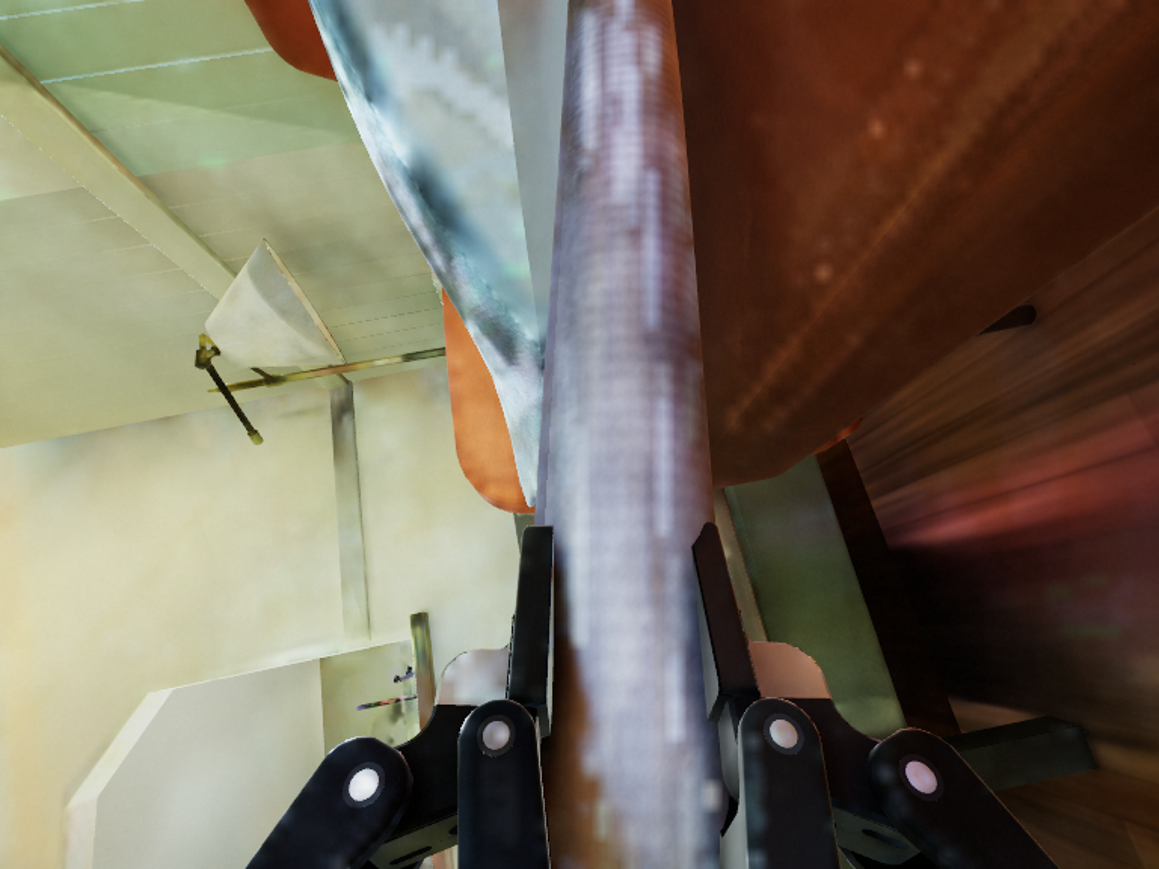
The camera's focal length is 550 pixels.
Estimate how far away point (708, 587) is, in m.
0.104
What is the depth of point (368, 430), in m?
1.767
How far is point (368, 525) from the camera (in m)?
1.666
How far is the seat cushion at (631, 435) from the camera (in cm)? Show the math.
True size ≈ 3.9 cm
Opposite edges: (540, 440), (707, 431)
Apparent size = sqrt((707 - 540)^2 + (440 - 431)^2) = 167 px
Distance from the camera = focal length * true size / apparent size = 550 * 3.9 / 167 = 12.8 cm
